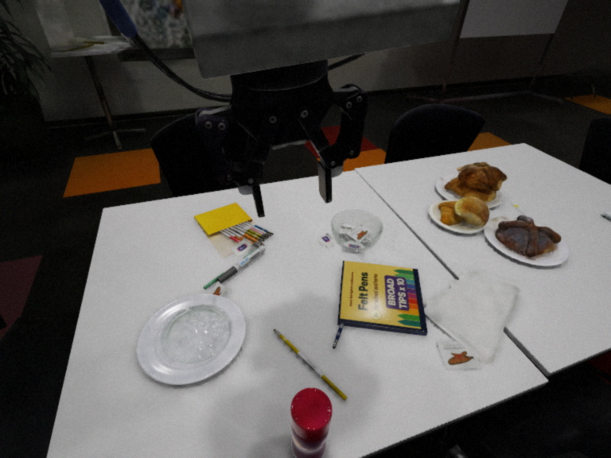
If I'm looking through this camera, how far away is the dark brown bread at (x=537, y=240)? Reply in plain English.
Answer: The dark brown bread at (x=537, y=240) has a depth from the camera of 80.5 cm.
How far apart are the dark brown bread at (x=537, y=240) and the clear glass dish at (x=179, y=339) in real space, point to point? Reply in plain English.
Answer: distance from the dark brown bread at (x=537, y=240) to the clear glass dish at (x=179, y=339) is roughly 81.7 cm
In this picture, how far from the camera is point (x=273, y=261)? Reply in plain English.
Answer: Point (x=273, y=261) has a depth from the camera of 77.6 cm.
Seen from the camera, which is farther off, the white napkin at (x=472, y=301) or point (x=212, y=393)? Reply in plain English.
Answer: Depth comparison of the white napkin at (x=472, y=301) and point (x=212, y=393): the farther is the white napkin at (x=472, y=301).
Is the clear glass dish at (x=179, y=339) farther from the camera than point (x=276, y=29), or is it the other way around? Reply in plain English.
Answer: Comparing how far the clear glass dish at (x=179, y=339) and point (x=276, y=29) are from the camera, the farther is the clear glass dish at (x=179, y=339).
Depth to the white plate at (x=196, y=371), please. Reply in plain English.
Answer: The camera's distance to the white plate at (x=196, y=371) comes out to 55.6 cm.
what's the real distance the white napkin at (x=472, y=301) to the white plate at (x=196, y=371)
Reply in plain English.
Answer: Taking depth into account, the white napkin at (x=472, y=301) and the white plate at (x=196, y=371) are 54.4 cm apart.
